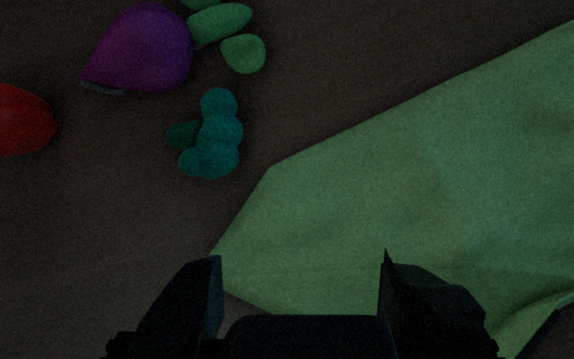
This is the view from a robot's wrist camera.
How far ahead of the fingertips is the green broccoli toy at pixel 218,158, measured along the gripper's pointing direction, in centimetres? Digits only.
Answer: 13.3
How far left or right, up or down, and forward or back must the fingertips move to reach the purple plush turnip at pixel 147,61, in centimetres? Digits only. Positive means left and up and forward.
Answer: (8.8, 5.3, 15.4)
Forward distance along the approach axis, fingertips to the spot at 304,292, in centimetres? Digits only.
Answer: 11.1
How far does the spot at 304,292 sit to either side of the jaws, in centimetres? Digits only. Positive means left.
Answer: -0.7
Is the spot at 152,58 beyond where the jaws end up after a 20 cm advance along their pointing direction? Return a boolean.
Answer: False
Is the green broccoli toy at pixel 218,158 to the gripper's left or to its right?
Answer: left
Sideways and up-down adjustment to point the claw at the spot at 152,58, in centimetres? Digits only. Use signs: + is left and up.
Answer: (8.5, 5.5)
